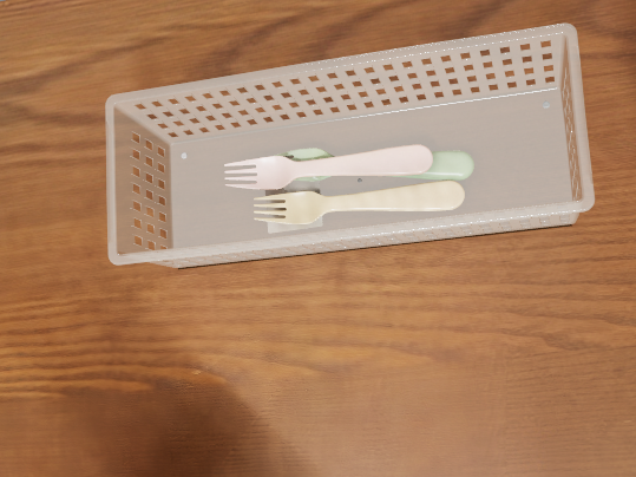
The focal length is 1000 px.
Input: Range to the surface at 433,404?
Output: 719 mm
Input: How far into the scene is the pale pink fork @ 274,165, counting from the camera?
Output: 771 mm
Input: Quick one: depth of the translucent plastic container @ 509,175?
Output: 732 mm
